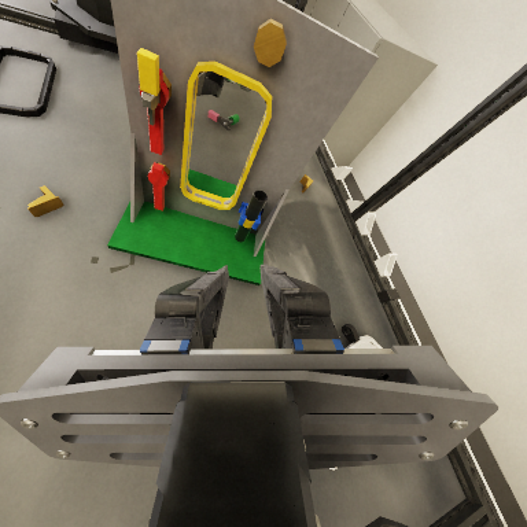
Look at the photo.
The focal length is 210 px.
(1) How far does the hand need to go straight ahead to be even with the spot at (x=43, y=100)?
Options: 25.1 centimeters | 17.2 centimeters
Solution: 25.1 centimeters
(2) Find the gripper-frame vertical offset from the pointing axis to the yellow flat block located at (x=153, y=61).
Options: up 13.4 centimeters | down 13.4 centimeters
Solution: up 13.4 centimeters
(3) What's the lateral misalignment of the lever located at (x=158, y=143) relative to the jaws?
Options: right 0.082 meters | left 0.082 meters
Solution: left 0.082 meters
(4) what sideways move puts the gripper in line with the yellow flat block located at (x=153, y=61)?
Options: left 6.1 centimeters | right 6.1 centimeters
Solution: left 6.1 centimeters
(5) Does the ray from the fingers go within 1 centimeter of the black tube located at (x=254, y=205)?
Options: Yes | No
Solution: No
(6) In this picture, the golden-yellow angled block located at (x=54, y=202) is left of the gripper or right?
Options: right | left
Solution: left
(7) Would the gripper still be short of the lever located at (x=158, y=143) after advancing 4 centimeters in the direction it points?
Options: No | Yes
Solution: Yes
